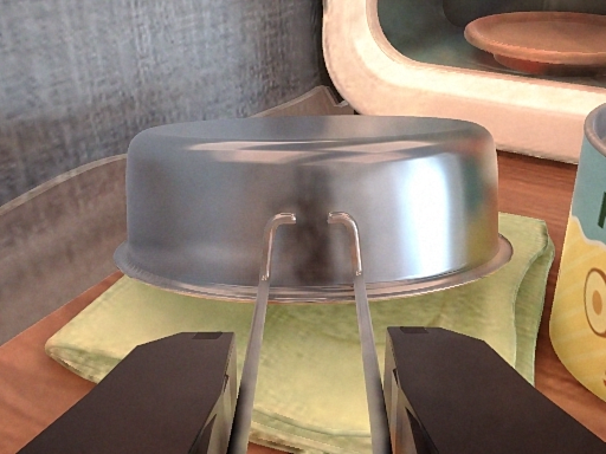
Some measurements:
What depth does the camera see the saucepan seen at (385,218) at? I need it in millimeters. 135
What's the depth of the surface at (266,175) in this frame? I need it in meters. 0.132
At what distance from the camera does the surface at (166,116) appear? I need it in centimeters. 23.9
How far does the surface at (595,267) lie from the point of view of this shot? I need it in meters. 0.152
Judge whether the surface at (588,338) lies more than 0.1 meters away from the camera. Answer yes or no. yes
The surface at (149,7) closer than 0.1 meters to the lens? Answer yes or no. no
